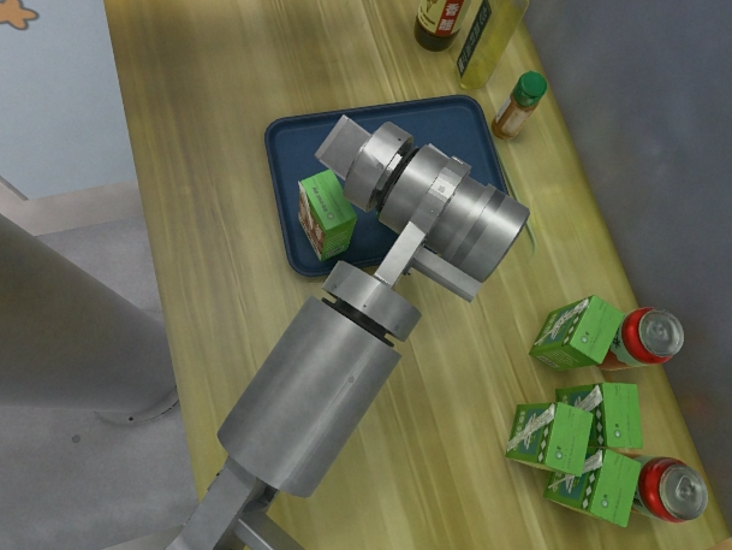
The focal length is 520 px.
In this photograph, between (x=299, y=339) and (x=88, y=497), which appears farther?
(x=88, y=497)

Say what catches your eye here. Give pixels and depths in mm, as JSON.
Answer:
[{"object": "green drink box", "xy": [601, 482], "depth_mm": 506}, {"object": "vinegar bottle", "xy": [429, 29], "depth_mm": 699}]

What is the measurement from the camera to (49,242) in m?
0.929

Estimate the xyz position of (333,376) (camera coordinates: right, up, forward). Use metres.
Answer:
(-0.016, -0.050, 0.258)

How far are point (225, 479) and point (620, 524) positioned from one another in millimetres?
416

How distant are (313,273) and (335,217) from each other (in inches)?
4.06

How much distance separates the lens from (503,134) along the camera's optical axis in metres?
0.702

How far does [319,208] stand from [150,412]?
533mm

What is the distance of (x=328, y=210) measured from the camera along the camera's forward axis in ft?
1.778

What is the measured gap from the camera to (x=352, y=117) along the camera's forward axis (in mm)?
690

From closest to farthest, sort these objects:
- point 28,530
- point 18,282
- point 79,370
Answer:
point 18,282, point 79,370, point 28,530

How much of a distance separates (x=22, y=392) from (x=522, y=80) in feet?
2.014

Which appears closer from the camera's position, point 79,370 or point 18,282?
point 18,282

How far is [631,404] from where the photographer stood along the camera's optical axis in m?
0.529

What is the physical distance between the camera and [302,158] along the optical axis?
0.669 m

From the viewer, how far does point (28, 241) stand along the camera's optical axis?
0.413m

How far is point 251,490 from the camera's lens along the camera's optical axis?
25.9 cm

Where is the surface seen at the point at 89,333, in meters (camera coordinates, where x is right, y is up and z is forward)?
(-0.264, -0.056, 0.501)
